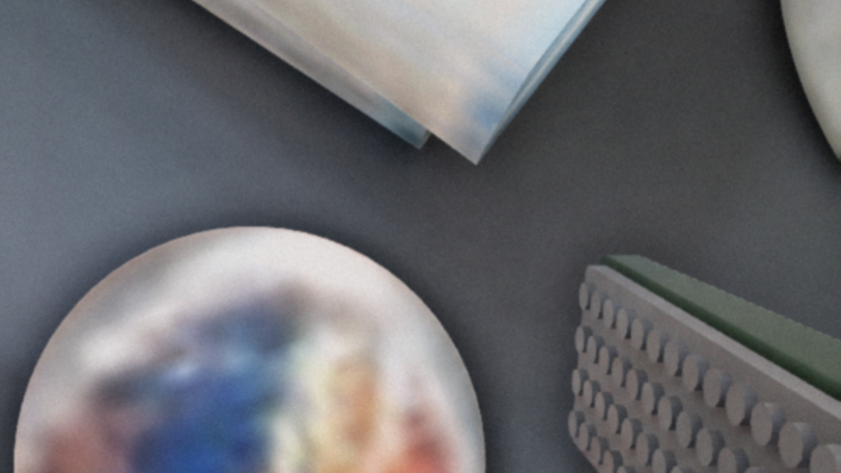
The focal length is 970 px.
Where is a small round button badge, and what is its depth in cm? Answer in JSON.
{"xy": [263, 374], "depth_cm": 12.4}
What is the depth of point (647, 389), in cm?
9.2
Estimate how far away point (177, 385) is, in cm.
12.3
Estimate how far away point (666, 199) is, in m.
0.142
